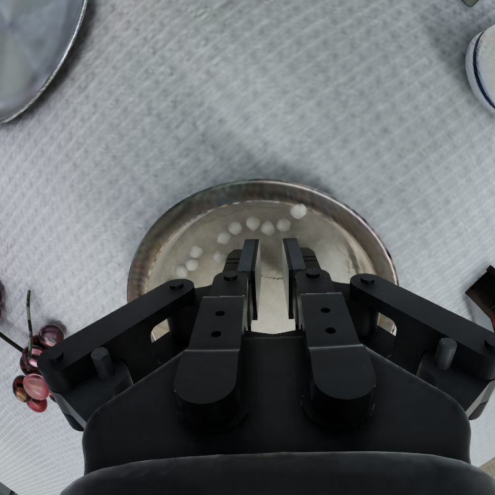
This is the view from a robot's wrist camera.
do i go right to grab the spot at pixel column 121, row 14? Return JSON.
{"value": false}
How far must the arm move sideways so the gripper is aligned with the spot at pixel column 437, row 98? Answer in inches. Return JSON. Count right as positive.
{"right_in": 3.6}
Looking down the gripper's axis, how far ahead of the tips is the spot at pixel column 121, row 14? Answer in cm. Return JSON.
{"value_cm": 3.2}
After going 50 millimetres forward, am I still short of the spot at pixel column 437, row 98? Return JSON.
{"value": false}
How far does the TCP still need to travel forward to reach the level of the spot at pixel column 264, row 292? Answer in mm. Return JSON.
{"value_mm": 8}
